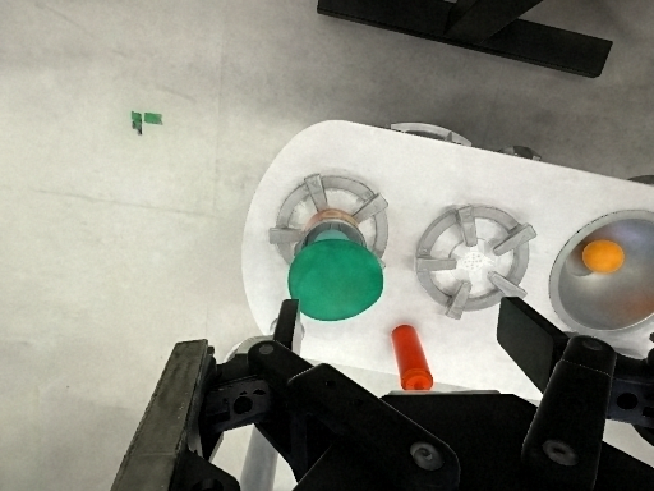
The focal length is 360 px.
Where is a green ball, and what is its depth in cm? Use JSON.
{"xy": [317, 274], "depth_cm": 24.3}
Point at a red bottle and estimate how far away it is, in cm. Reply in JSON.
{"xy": [411, 361], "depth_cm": 39.3}
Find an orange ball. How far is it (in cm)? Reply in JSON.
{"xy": [606, 249], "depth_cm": 45.8}
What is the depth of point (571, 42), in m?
0.737
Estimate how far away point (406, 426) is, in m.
0.075
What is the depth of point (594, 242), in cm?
47.4
